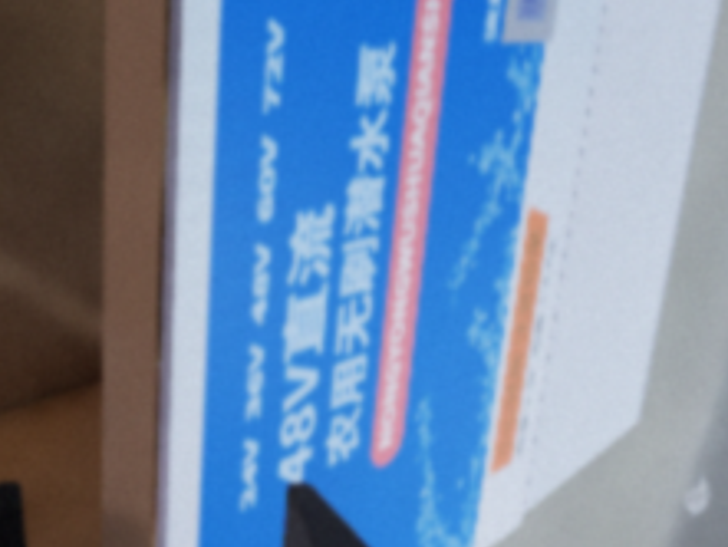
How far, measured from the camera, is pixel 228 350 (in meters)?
0.184

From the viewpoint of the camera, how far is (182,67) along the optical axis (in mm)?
152

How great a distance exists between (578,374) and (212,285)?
205mm

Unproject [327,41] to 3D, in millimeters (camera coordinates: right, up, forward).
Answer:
(-8, 52, 182)

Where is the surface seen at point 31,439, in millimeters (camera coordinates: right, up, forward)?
(-157, -80, 372)

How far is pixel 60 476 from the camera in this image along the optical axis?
1.120 ft

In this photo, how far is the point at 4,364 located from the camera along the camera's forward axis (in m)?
0.391

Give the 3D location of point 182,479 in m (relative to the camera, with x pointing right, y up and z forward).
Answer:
(-0.041, -0.047, 0.184)

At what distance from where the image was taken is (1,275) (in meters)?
0.375

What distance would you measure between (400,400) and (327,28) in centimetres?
11.3

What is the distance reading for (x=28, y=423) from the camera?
1.273 ft

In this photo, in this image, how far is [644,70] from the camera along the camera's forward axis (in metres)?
0.317

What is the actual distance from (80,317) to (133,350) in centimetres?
39.2

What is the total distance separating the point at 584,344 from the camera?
1.118 feet

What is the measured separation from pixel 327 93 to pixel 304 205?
0.026 m

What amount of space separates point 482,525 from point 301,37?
20.2 cm

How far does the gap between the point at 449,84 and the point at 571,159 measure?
0.263 ft

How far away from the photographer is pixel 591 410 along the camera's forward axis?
14.42 inches
